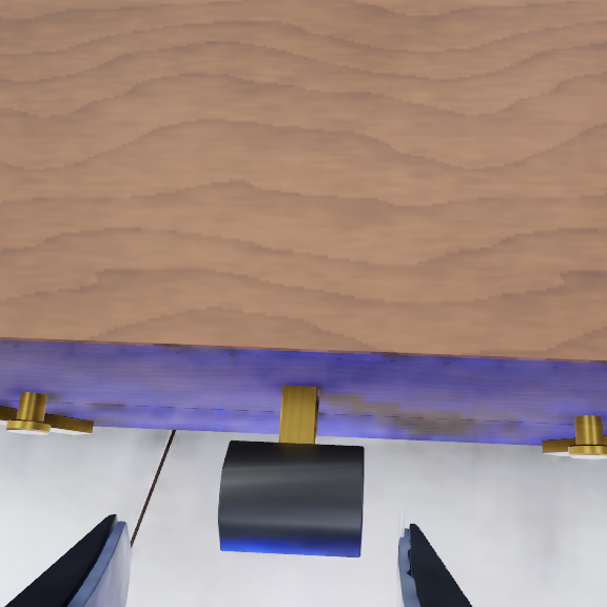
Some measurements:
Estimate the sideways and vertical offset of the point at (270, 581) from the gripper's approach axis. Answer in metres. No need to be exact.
left by 0.01; down by 0.06
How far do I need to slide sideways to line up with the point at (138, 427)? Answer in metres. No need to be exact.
left by 0.04
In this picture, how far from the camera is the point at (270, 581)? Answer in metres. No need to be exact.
0.17
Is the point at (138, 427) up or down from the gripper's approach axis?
down
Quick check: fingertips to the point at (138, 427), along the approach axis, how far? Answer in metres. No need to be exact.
0.07
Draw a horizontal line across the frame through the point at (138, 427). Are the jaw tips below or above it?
below
